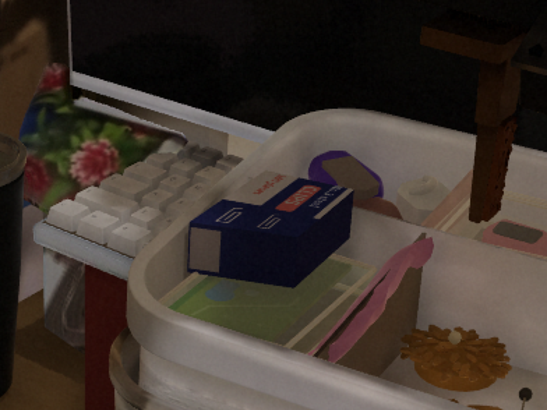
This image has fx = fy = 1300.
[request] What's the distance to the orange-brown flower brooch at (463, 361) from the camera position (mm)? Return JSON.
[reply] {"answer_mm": 500}
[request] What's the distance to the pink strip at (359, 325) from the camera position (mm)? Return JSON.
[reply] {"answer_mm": 454}
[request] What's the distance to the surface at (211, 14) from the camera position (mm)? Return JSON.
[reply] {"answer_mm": 762}
